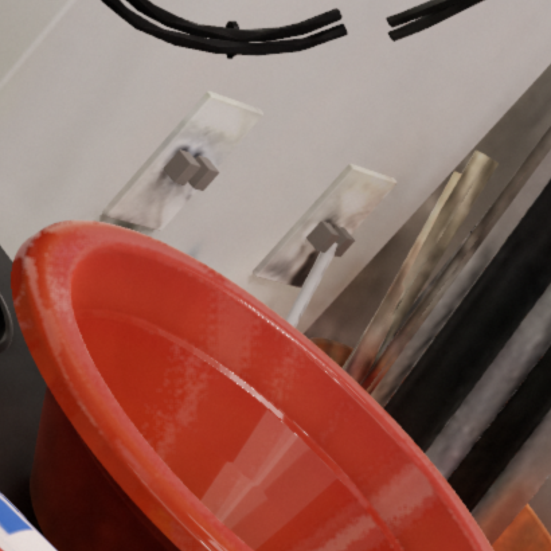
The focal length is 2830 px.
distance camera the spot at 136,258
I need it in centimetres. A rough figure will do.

78

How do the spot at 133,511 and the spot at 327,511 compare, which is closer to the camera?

spot at 133,511

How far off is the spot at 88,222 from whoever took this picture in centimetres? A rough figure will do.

77

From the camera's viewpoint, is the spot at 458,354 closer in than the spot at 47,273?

No.

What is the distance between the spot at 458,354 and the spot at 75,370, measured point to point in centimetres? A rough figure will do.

152

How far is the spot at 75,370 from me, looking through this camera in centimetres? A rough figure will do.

69

